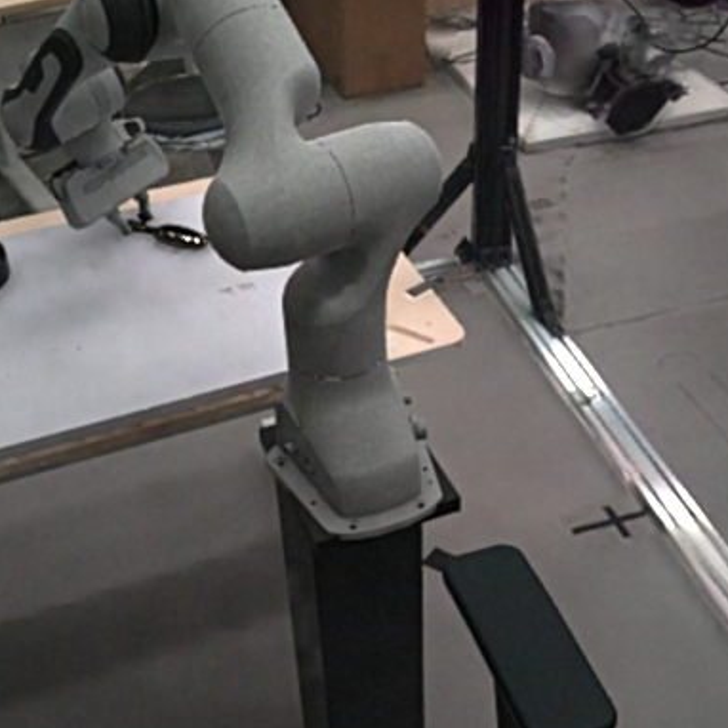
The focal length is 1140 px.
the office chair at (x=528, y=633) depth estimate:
1.1 meters
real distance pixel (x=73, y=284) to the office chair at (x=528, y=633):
0.9 meters
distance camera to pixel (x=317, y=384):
1.2 meters
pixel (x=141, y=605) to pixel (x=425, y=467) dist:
0.9 meters
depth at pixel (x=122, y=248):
1.7 meters
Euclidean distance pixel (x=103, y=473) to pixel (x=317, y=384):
1.2 meters
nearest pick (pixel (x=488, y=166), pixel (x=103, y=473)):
pixel (x=103, y=473)
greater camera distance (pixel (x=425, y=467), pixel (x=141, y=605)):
pixel (x=141, y=605)
